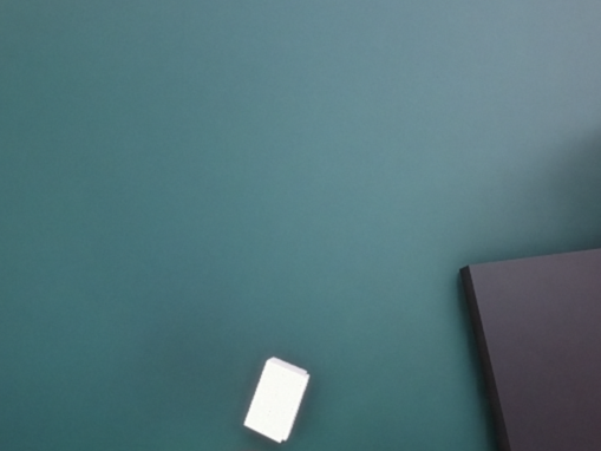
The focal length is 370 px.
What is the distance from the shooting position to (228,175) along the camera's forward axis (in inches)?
8.48

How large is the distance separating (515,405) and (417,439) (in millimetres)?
45

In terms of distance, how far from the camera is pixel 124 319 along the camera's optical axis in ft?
0.66

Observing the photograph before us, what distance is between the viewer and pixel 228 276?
0.658 ft

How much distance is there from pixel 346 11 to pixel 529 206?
15.3 centimetres

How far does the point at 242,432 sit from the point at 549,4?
0.28 metres

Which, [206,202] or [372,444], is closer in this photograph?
[372,444]

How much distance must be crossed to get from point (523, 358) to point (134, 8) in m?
0.31

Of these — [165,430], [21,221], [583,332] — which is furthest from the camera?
[21,221]

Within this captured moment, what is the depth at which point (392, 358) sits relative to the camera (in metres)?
0.18

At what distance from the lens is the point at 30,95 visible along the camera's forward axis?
0.25 m

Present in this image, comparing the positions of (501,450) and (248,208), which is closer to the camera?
(501,450)

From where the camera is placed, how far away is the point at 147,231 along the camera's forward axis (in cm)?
21.4

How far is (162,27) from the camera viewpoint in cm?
24.8

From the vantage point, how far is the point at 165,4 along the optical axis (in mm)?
253

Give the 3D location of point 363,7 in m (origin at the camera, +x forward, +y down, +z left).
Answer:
(0.230, -0.131, -0.037)

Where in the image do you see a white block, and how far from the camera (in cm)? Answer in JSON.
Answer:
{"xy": [283, 402], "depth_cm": 16.7}

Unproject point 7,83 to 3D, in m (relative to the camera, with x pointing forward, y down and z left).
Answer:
(0.257, -0.104, 0.215)
